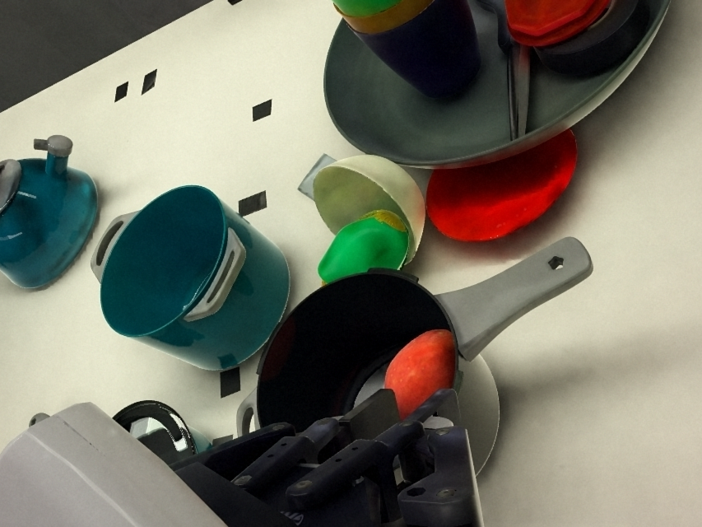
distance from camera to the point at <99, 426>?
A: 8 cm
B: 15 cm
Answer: B
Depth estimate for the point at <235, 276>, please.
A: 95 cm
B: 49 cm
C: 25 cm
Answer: B
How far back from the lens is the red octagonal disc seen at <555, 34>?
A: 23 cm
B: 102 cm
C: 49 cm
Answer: C
